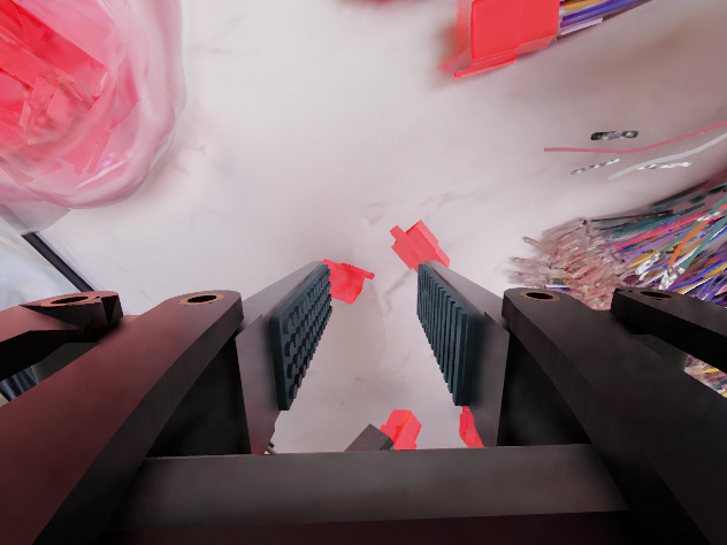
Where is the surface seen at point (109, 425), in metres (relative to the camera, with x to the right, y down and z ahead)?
(-0.016, 0.010, 0.019)

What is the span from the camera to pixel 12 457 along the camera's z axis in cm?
1.7

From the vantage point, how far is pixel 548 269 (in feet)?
0.438

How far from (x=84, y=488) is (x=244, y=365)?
0.030m

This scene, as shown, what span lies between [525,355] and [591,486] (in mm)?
24

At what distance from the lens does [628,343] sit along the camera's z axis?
0.086 ft

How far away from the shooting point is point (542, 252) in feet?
0.443

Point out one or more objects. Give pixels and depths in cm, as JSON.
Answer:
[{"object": "red plastic connector housing", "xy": [413, 244], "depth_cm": 13.8}, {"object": "single black cable", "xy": [40, 247], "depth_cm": 26.5}]

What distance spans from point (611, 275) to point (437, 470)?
148 millimetres

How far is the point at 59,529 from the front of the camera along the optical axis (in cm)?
1.4

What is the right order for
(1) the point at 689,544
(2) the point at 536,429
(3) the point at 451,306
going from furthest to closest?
1. (3) the point at 451,306
2. (2) the point at 536,429
3. (1) the point at 689,544

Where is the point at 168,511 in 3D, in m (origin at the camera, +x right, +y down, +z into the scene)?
(-0.013, 0.016, 0.019)

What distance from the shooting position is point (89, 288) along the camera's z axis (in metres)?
0.273

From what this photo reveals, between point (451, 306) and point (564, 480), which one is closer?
point (564, 480)

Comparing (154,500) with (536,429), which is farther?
(536,429)

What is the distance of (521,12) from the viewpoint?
0.095 m

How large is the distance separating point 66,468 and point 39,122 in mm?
165

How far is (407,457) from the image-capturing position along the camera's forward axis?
0.020 metres
